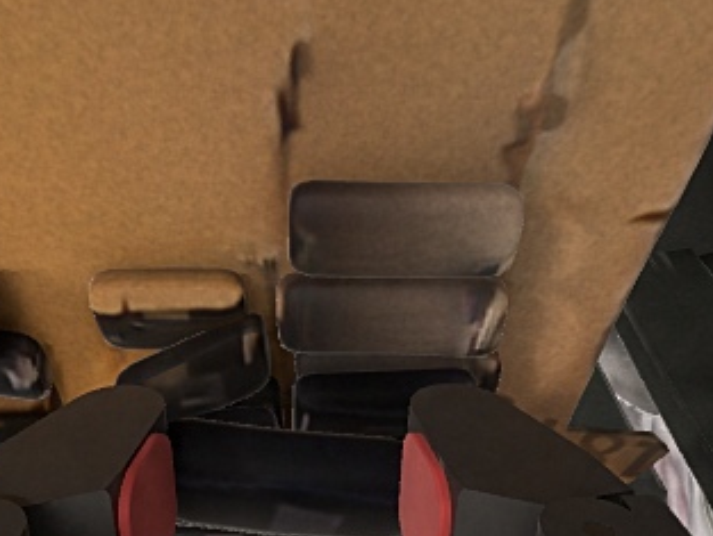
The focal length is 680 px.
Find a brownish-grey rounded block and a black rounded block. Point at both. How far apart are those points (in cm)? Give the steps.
Brownish-grey rounded block: pixel (454, 325), depth ≈ 26.9 cm
Black rounded block: pixel (206, 468), depth ≈ 17.6 cm
Difference in the image plane ≈ 9.5 cm
Depth difference = 26.9 - 17.6 = 9.3 cm
Distance = sqrt(difference in the image plane^2 + depth difference^2) = sqrt(9.5^2 + 9.3^2) = 13.3 cm
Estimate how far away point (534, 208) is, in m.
0.26
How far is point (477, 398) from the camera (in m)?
0.18
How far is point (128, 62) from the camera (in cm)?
22.1
